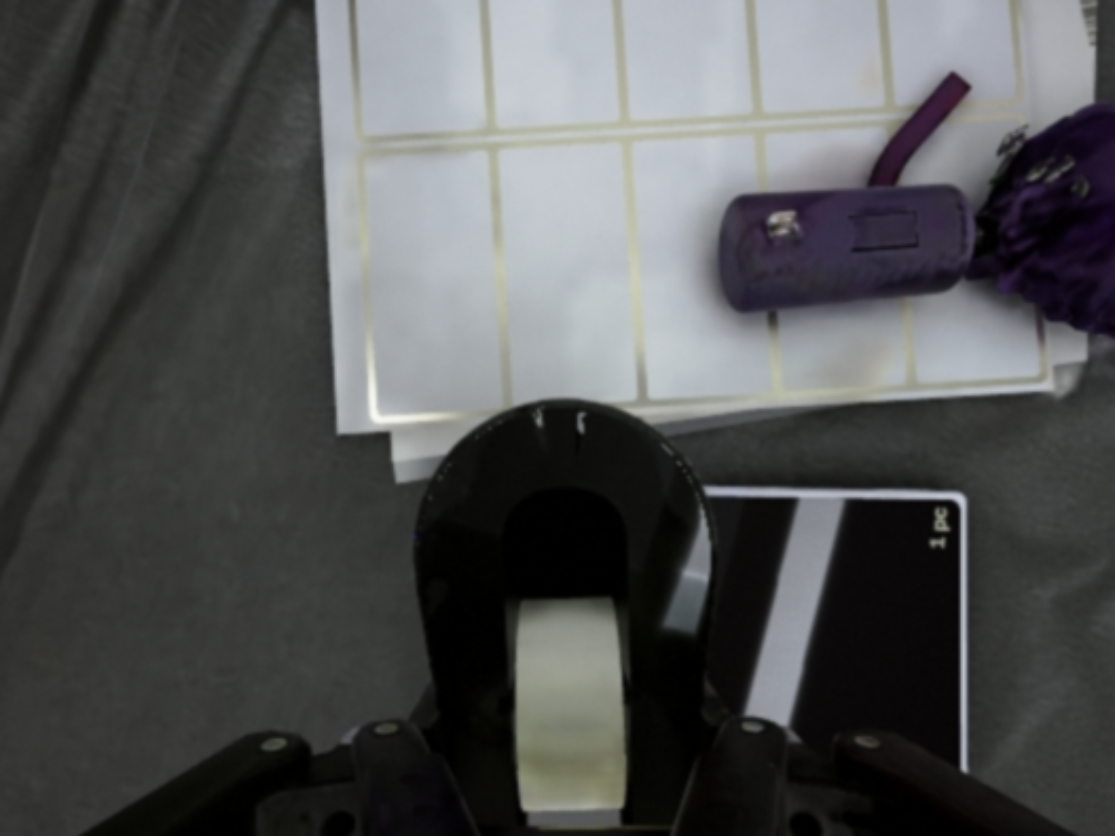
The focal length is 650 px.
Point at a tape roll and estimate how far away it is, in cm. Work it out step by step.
Pixel: (551, 638)
Edges: (497, 703), (641, 703)
Size in the image = 641 − 497 = 144 px
Real size ≈ 3.0 cm
Depth = focal length × real size / size in the image = 650 × 3.0 / 144 = 13.5 cm
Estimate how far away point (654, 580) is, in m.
0.13
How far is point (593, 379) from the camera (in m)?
0.24
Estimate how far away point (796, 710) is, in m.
0.23
